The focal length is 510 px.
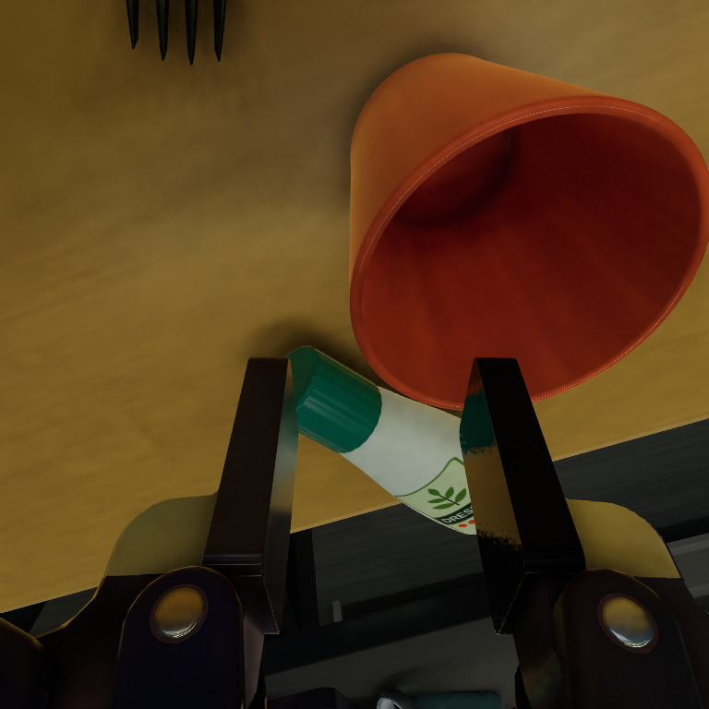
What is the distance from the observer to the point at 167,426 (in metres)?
0.248

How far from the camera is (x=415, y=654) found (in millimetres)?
322

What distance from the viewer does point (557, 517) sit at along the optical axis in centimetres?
6.4

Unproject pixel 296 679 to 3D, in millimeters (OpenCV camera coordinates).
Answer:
(-36, 206, 324)

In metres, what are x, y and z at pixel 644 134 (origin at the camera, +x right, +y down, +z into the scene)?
(0.056, -0.043, 0.100)

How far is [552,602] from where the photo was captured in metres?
0.059

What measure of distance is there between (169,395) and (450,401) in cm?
14.9

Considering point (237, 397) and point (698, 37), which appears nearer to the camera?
point (698, 37)

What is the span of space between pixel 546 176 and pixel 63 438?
9.28 inches

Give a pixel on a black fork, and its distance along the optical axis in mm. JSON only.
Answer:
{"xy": [191, 23], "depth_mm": 129}

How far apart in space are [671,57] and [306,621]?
661mm

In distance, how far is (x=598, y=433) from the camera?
298 mm

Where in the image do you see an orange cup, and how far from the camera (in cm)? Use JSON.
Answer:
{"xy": [578, 201], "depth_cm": 14.5}

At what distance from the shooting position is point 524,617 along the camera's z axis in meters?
0.065

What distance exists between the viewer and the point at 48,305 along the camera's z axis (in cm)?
19.4

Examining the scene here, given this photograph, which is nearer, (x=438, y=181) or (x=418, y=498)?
(x=438, y=181)

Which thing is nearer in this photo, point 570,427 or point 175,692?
point 175,692

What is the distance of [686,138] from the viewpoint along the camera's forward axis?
0.092 m

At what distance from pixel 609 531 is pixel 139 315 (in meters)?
0.185
